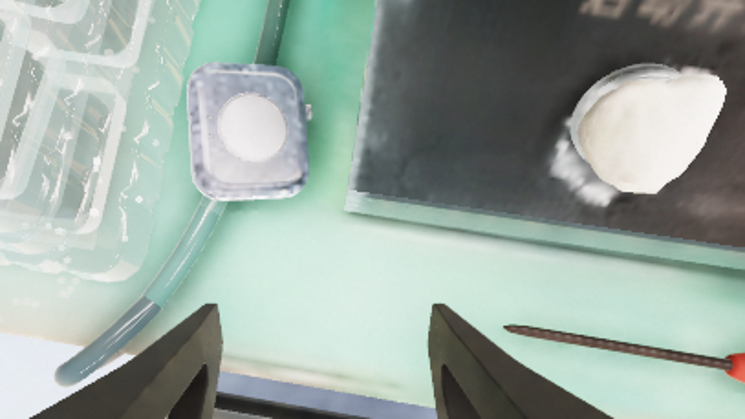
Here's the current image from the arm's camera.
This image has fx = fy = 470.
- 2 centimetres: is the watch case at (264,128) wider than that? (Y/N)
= Y
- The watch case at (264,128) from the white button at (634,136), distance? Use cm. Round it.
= 10
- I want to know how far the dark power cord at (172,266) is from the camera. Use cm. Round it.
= 15
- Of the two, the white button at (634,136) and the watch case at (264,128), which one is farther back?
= watch case
